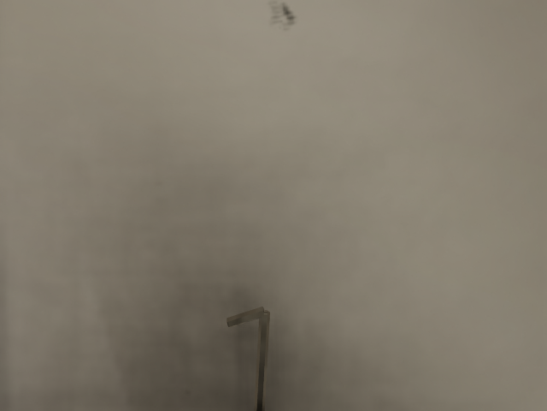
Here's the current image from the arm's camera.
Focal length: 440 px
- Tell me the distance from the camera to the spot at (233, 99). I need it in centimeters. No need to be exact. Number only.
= 13
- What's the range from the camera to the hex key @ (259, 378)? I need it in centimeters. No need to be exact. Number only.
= 11
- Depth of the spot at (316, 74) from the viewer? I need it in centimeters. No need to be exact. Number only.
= 13
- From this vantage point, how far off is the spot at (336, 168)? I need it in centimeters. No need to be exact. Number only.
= 13
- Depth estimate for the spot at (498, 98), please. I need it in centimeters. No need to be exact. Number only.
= 13
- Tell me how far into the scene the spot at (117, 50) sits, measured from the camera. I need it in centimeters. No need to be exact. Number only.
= 13
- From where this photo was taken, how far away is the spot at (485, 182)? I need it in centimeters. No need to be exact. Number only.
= 14
